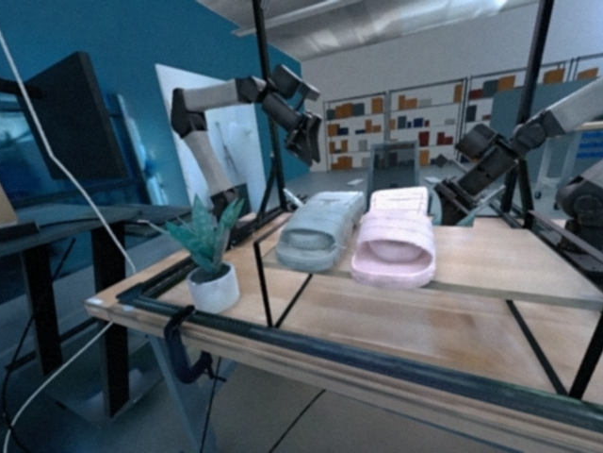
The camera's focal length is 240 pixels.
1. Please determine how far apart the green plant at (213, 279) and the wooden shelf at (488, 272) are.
approx. 45.9 cm
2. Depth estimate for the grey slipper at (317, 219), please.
approx. 37.2 cm
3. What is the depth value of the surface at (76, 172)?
approx. 86.5 cm
